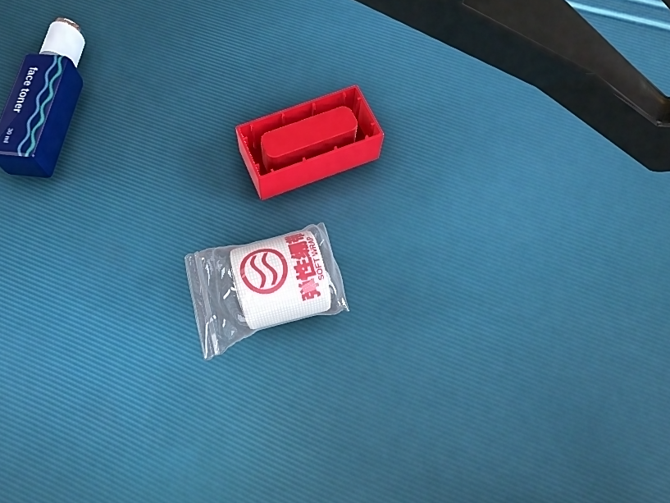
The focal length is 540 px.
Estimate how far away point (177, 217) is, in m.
0.272
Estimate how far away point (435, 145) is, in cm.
27.9
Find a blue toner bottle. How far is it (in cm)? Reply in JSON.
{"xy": [15, 151], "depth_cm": 26.2}
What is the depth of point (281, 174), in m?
0.252
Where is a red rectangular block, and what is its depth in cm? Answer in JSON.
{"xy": [319, 152], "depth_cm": 26.3}
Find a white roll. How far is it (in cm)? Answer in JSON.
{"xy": [240, 304], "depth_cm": 21.8}
